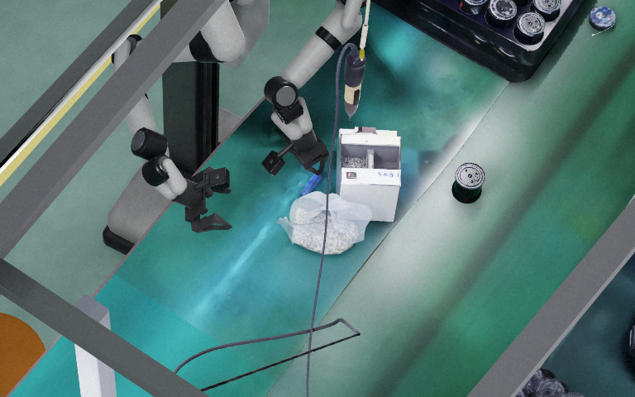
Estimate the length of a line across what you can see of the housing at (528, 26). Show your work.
Physical size ≈ 6.6 cm
Opposite edges: (516, 23), (542, 31)
Size in the image = sqrt((542 - 516)^2 + (31 - 23)^2) = 27 px
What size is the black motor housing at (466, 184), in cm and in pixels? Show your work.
Physical size ≈ 9.8 cm
Opposite edges: (462, 202), (473, 162)
Size in the image = sqrt((473 - 462)^2 + (202 - 162)^2) = 41 px
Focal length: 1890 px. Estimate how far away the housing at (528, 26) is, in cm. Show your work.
Depth = focal length * physical size / size in the image = 1890 * 6.6 / 27 = 462.0 cm
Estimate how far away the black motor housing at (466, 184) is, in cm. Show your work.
Depth = focal length * physical size / size in the image = 1890 * 9.8 / 41 = 451.8 cm
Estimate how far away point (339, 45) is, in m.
4.234
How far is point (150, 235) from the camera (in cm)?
437.4
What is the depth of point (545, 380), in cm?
416.3
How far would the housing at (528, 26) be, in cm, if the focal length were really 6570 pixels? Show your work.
Depth = focal length * physical size / size in the image = 6570 * 6.6 / 27 = 1606.0 cm
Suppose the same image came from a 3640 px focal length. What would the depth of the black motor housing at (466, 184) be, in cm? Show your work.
Depth = focal length * physical size / size in the image = 3640 * 9.8 / 41 = 870.0 cm
